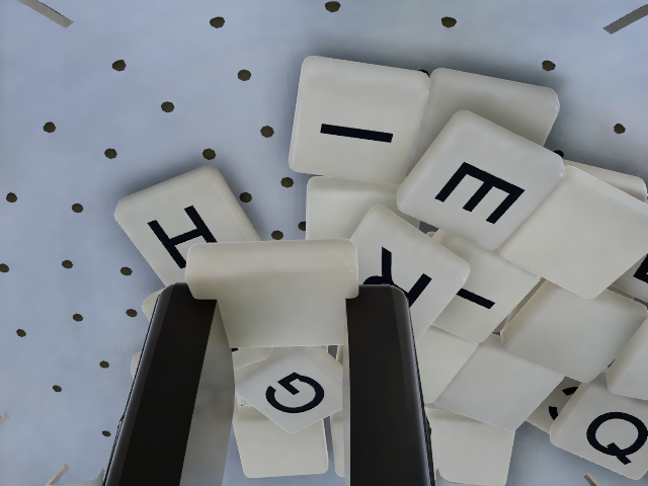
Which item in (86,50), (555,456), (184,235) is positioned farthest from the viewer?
(555,456)

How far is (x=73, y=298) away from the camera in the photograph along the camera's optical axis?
13.7 cm

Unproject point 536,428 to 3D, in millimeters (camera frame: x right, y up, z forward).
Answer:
(46, -40, 155)

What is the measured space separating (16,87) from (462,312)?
79 millimetres

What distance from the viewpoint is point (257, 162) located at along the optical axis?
0.118 meters

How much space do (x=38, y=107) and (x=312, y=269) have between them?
0.055 meters

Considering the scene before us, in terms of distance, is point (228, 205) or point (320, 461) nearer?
point (228, 205)

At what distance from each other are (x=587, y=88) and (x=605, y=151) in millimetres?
13

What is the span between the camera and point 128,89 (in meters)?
0.108

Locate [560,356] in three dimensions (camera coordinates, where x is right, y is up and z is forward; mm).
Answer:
(43, -21, 130)

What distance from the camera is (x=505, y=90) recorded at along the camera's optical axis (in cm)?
10.3

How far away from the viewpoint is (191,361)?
0.074 m

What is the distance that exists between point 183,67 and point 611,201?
6.7 cm

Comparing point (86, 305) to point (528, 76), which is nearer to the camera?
point (528, 76)

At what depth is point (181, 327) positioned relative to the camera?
0.078m

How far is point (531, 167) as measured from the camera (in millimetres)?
105

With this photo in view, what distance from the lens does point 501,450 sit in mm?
152
